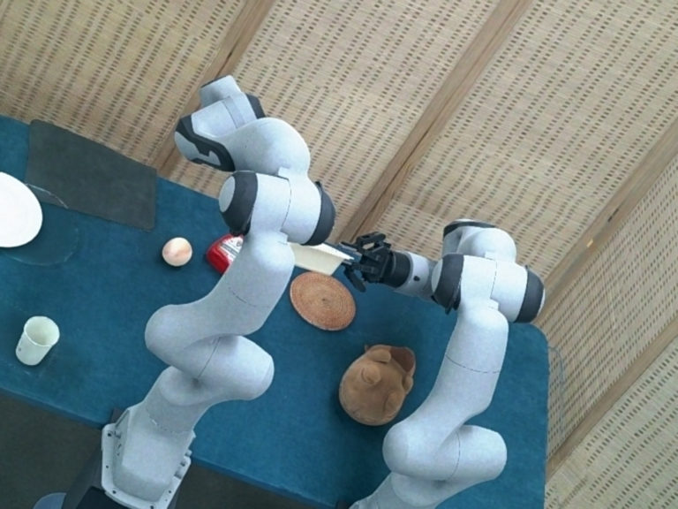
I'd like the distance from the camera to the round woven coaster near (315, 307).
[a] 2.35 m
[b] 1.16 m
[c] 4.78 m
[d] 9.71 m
[c]
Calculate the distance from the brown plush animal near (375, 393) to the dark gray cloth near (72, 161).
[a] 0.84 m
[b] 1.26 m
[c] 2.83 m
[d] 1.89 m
[a]
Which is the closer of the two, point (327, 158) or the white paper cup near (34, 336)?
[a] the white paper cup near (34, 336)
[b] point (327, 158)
[a]
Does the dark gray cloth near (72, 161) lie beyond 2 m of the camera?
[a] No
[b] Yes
[b]
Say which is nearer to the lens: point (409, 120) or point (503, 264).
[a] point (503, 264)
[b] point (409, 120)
[a]
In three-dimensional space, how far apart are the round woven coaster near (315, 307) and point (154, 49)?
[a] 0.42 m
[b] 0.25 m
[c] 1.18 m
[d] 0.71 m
[d]
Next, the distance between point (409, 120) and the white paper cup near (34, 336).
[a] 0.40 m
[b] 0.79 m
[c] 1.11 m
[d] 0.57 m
[c]
